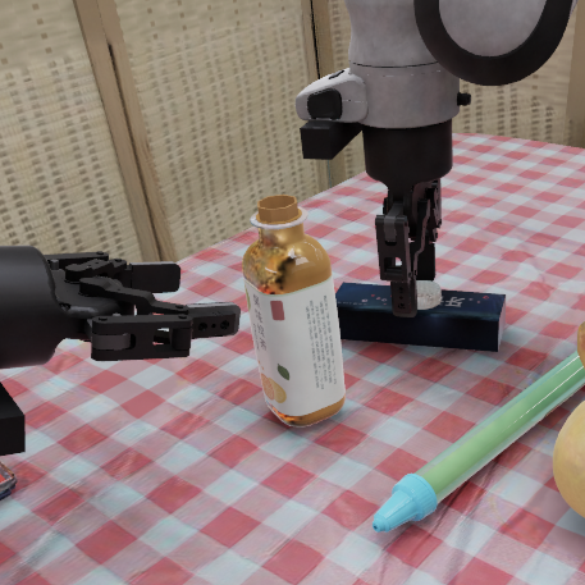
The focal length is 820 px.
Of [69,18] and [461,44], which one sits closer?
[461,44]

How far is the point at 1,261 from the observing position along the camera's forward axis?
0.506 m

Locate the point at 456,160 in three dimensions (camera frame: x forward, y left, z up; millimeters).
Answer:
(1220, -244, 191)

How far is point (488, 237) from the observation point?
96.4 cm

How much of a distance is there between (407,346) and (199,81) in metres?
0.731

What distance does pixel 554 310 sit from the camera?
792 mm

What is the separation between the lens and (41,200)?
1160mm

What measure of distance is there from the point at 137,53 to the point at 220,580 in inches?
35.03

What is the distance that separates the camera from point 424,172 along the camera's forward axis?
679 mm

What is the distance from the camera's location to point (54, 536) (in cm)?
58.7

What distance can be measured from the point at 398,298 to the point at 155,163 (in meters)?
0.670

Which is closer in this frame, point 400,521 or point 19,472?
point 400,521

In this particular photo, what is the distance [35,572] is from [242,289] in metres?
0.422

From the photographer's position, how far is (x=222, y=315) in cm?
54.9

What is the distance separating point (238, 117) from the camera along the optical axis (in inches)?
56.82

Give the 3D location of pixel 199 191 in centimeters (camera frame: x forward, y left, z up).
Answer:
(139.4, 14.5, 15.9)

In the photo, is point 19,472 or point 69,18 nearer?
point 19,472

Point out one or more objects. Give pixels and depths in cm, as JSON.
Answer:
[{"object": "orange juice drink bottle", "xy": [278, 270], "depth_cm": 60.0}, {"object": "green water gun", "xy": [544, 397], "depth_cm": 61.9}]
